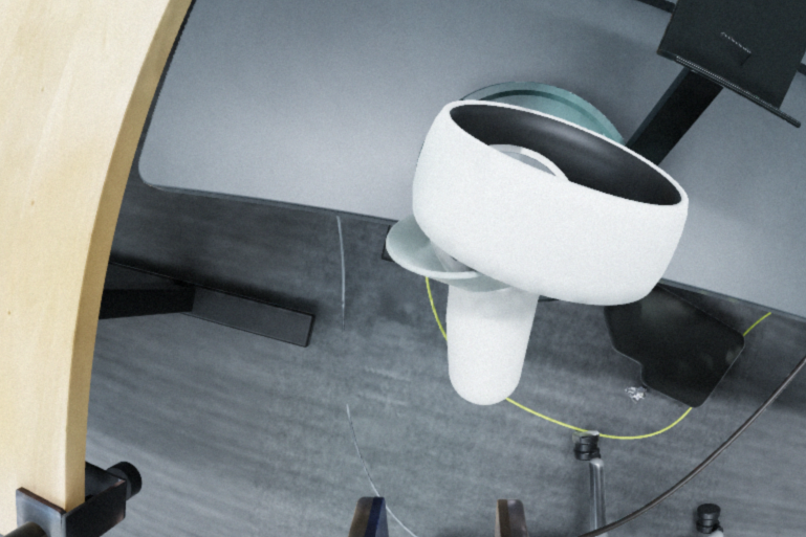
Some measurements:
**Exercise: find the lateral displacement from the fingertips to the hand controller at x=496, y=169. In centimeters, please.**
Right 1.4 centimeters

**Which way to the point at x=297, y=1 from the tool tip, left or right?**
Left

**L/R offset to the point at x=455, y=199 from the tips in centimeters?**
Right 0.4 centimeters

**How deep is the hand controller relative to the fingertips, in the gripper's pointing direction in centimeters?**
About 1.6 centimeters

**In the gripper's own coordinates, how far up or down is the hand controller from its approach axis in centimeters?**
Up 9.2 centimeters

